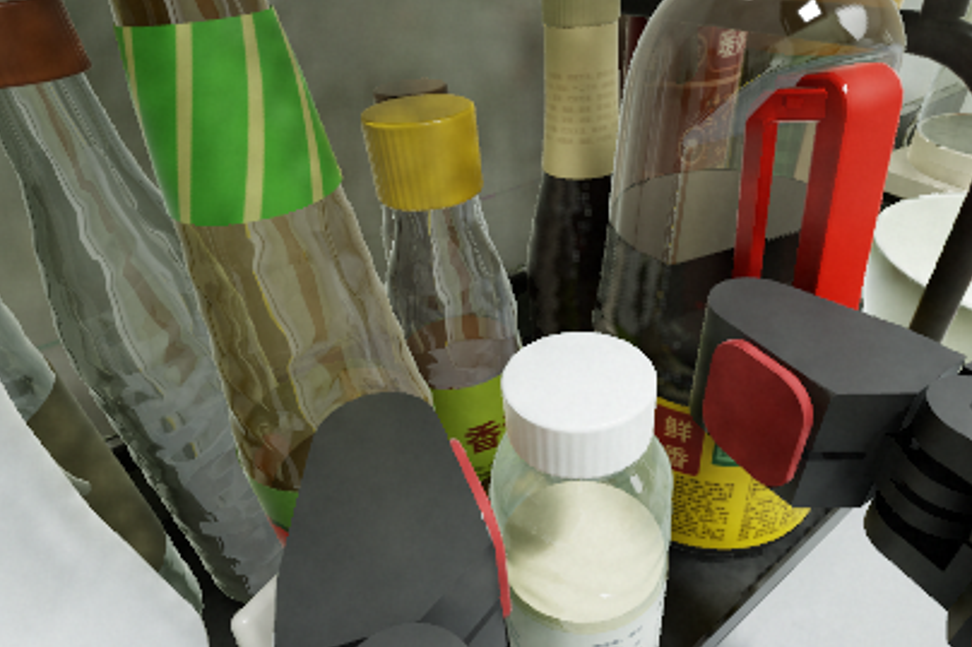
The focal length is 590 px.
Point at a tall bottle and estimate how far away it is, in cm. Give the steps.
Pixel: (275, 179)
Edges: (173, 223), (335, 158)
Size in pixels = √((335 - 173)² + (223 - 158)²) = 175 px
Physical size ≈ 3.7 cm
Depth = focal length × physical size / size in pixels = 590 × 3.7 / 175 = 12.5 cm
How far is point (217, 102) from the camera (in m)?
0.113
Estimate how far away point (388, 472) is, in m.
0.110
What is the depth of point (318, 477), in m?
0.110
